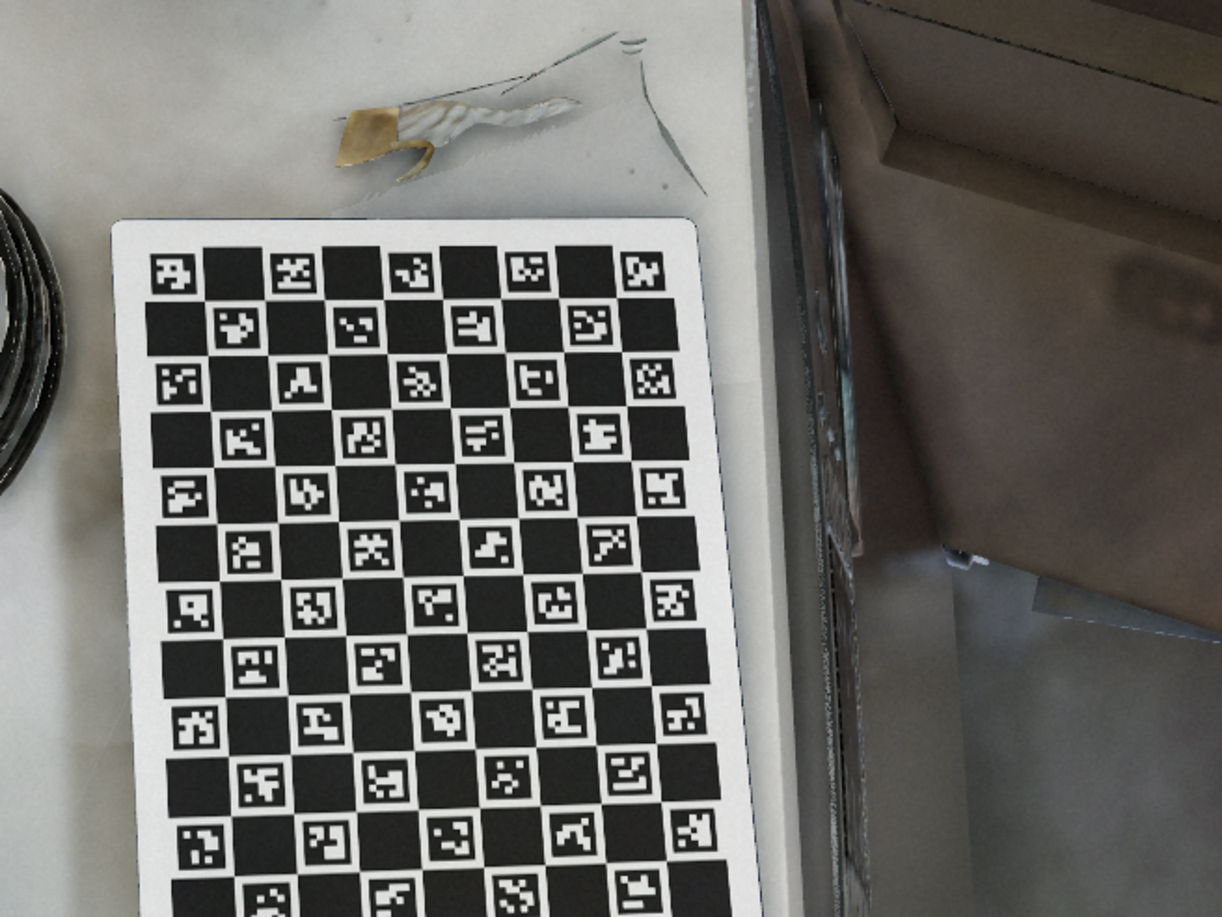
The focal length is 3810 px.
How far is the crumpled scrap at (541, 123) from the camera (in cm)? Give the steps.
Real size ≈ 11.3 cm
Edge pixels: (346, 123), (662, 123)
Apparent size = 662 - 346 = 316 px
Depth = focal length * real size / apparent size = 3810 * 11.3 / 316 = 136.2 cm
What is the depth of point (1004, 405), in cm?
182.0
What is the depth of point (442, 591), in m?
1.252
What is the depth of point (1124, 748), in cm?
213.7
